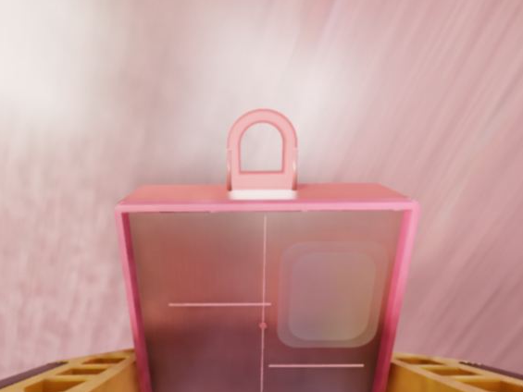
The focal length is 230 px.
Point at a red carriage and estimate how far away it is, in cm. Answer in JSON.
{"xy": [279, 285], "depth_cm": 6.1}
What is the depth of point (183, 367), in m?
0.069
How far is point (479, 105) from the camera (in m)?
0.110
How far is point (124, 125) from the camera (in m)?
0.116
